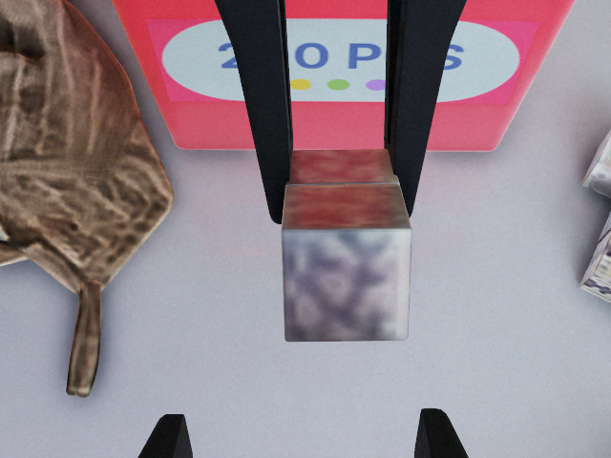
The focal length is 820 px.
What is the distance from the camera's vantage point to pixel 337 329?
13.2 centimetres

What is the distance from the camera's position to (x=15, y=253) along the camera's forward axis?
30.6cm

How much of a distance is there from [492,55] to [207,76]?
0.09 meters

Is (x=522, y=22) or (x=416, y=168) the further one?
(x=522, y=22)

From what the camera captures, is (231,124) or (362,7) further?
(231,124)

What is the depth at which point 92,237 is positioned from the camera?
315 millimetres

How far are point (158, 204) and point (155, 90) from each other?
52 mm

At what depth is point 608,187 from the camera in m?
0.32

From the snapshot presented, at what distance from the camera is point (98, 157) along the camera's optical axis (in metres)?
0.32

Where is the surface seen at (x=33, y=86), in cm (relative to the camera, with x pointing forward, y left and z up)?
(32.4, 10.7, 5.6)

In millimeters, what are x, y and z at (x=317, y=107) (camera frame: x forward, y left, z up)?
(293, -4, 44)

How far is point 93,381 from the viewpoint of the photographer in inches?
11.54

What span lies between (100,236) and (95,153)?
0.107 ft

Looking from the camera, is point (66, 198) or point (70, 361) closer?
point (70, 361)

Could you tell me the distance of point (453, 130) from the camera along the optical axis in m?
0.31

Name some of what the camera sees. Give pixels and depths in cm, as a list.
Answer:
- brown striped cloth [46,162]: 31.5 cm

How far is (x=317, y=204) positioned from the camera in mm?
134

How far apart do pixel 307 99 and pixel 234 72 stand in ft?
0.10
